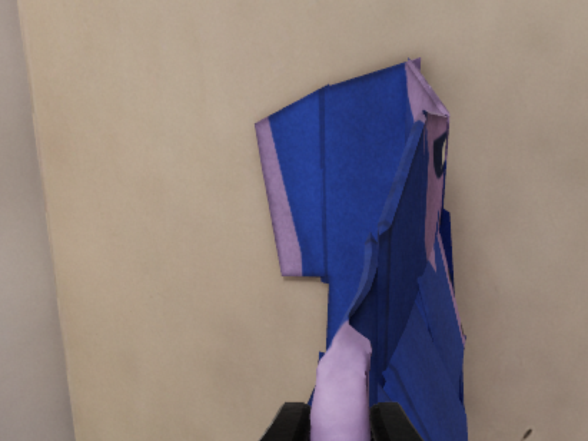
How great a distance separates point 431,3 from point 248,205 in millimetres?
196

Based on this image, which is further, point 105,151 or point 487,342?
point 105,151

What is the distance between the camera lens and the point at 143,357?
567 millimetres

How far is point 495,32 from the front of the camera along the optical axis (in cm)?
31.6

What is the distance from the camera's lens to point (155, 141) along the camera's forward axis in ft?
1.551

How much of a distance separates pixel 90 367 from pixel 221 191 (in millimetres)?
297

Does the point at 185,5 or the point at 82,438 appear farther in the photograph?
the point at 82,438

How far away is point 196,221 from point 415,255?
0.928ft

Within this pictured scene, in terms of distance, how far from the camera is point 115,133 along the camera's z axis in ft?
1.622

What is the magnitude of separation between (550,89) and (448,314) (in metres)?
0.136

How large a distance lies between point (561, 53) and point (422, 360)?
0.616 feet

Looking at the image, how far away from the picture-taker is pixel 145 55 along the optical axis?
0.452 metres

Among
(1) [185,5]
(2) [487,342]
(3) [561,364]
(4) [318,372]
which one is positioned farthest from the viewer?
(1) [185,5]

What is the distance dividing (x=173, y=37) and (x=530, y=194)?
27.7 cm

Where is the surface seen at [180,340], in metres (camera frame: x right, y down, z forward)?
(-0.105, 0.112, 0.530)

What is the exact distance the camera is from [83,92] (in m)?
0.499

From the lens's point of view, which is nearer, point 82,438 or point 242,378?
point 242,378

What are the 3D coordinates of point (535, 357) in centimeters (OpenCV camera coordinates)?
(15.7, 8.9, 35.5)

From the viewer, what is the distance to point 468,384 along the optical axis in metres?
0.386

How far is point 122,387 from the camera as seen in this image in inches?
23.67

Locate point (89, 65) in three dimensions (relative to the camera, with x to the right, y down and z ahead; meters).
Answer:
(-0.168, -0.127, 0.486)

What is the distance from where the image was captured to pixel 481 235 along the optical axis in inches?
13.84

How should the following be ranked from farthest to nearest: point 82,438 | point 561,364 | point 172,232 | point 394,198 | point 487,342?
point 82,438 → point 172,232 → point 487,342 → point 561,364 → point 394,198
